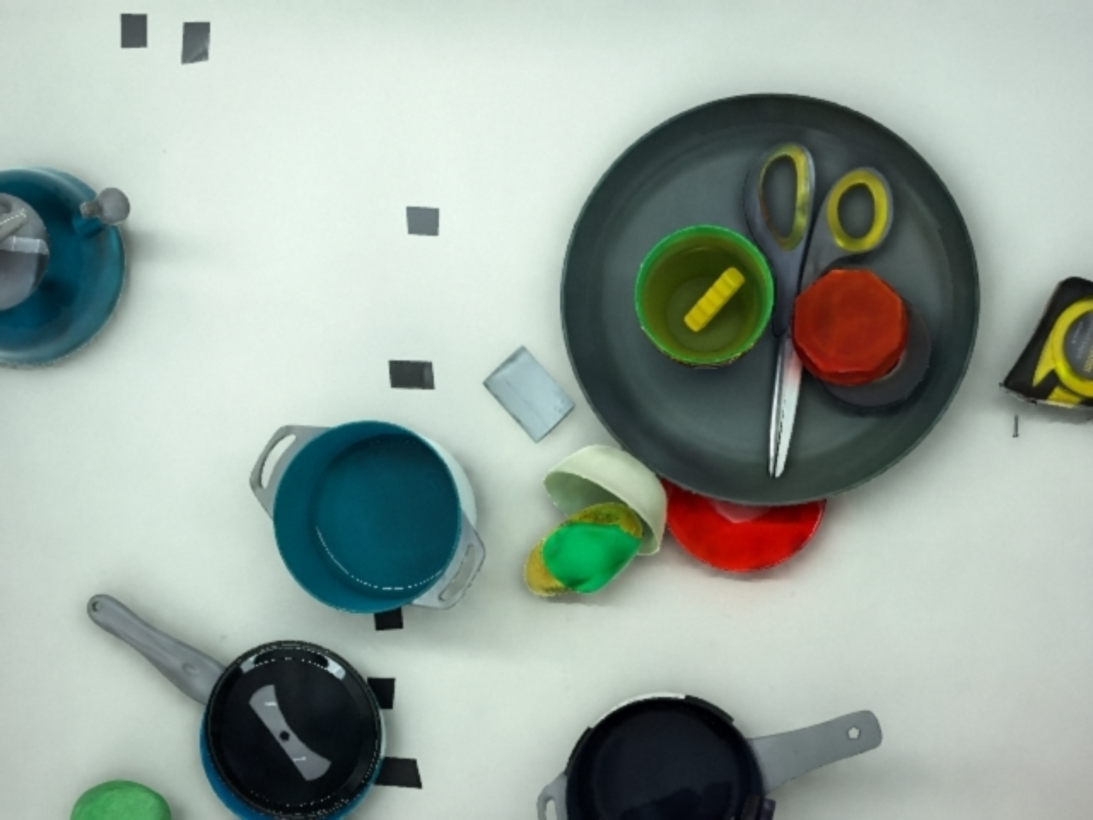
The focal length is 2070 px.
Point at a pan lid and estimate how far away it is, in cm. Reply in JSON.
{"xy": [298, 713], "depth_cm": 126.5}
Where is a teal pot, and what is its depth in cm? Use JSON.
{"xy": [344, 527], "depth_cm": 130.3}
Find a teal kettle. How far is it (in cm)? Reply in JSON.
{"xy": [98, 260], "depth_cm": 129.2}
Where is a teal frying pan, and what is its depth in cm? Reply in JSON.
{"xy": [166, 653], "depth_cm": 128.9}
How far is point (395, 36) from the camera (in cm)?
131.7
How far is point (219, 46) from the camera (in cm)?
133.0
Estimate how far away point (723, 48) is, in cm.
129.1
